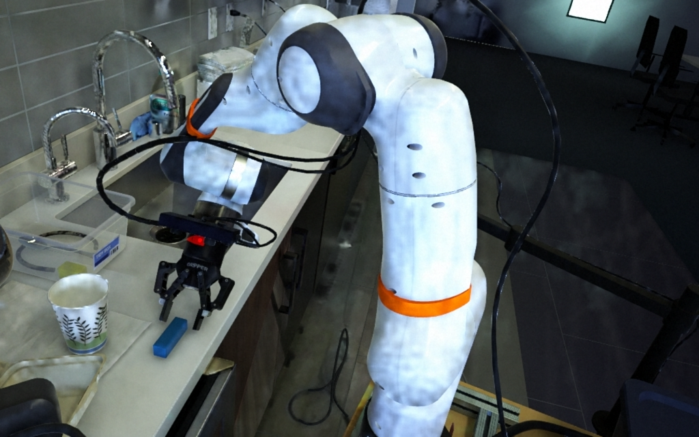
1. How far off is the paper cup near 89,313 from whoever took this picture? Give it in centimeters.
78.5
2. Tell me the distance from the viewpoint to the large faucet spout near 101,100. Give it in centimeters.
129.3
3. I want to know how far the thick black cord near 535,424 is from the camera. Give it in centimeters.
95.3
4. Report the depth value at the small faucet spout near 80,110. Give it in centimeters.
113.1
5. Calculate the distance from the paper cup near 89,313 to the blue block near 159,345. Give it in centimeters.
12.5
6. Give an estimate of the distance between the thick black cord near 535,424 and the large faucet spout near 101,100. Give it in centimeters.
125.2
